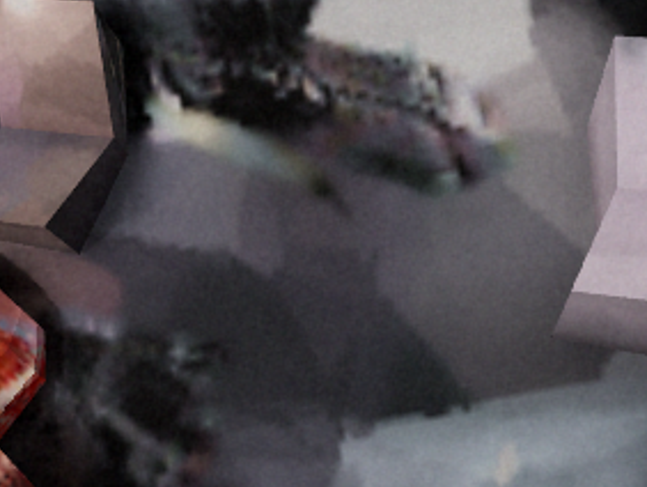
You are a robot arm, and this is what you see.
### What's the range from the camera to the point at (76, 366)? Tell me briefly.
Somewhere near 24.3 centimeters.

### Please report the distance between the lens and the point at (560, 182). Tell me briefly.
Around 24.3 centimeters.

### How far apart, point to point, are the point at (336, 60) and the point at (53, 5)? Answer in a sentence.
The distance is about 4.0 centimeters.

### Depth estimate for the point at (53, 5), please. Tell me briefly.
About 23.3 centimeters from the camera.

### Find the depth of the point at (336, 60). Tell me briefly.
Depth: 24.8 centimeters.

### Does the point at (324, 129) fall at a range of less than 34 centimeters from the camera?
yes

